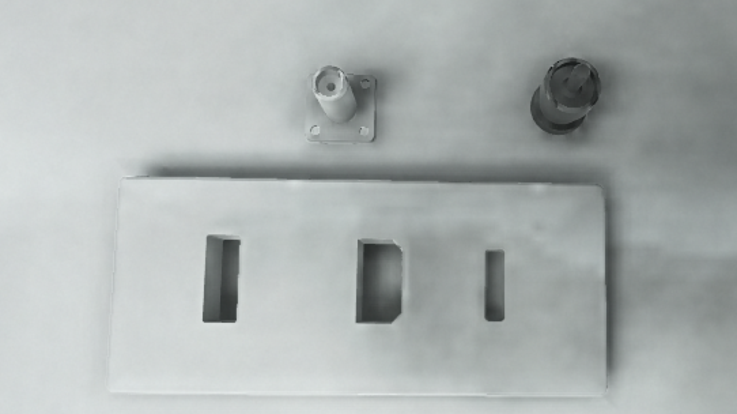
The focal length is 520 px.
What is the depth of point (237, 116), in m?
0.133
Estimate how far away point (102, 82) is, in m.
0.133
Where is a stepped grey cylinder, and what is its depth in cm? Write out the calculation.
Location: (574, 100)
Endpoints: (542, 129), (588, 62)
Span in pixels = √((588 − 542)² + (129 − 62)²) = 81 px
True span ≈ 1.9 cm
Depth = focal length × true span ÷ span in pixels = 520 × 1.9 ÷ 81 = 12.2 cm
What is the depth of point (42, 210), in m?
0.130
